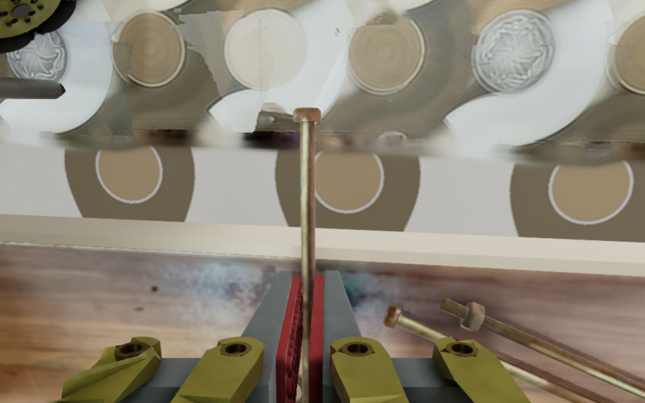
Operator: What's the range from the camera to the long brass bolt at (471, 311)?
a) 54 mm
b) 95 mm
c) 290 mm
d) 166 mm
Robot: d
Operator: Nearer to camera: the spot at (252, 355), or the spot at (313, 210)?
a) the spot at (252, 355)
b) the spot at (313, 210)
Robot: a
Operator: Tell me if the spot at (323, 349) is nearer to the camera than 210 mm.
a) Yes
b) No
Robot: a
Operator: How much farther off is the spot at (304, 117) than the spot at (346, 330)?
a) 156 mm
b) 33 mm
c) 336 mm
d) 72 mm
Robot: b
